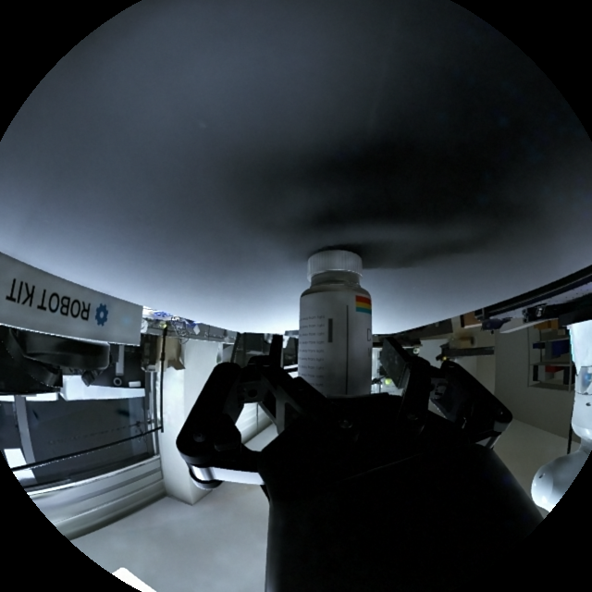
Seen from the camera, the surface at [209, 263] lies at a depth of 178 mm.
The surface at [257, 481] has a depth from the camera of 62 mm.
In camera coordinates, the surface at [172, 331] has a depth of 1735 mm.
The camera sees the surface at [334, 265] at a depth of 145 mm.
